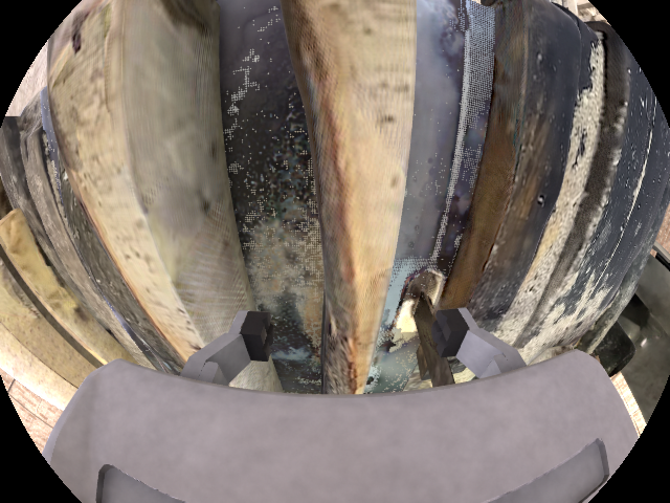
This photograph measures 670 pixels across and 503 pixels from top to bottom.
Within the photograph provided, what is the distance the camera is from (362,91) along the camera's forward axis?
8.4 cm

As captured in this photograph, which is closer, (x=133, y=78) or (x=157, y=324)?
(x=133, y=78)

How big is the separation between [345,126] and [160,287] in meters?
0.145

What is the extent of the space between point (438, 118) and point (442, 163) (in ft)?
0.140

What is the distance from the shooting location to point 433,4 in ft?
0.391

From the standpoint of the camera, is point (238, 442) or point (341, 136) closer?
point (238, 442)

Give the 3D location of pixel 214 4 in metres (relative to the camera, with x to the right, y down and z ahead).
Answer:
(-0.097, -0.198, 0.108)

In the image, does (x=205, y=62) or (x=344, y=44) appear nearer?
(x=344, y=44)

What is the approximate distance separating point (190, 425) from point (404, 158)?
0.407 ft

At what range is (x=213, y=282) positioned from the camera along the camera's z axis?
7.29 inches

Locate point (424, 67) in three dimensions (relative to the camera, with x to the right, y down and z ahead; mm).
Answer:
(75, -153, 155)

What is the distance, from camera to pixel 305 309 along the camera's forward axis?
30.5cm

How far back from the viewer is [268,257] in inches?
10.25

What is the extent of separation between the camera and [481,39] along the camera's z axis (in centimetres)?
13.2

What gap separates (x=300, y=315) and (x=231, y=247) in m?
0.135

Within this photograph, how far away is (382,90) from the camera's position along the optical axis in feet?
0.275

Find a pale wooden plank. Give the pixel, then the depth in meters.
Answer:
(365,169), 0.103 meters

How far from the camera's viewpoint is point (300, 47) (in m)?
0.085
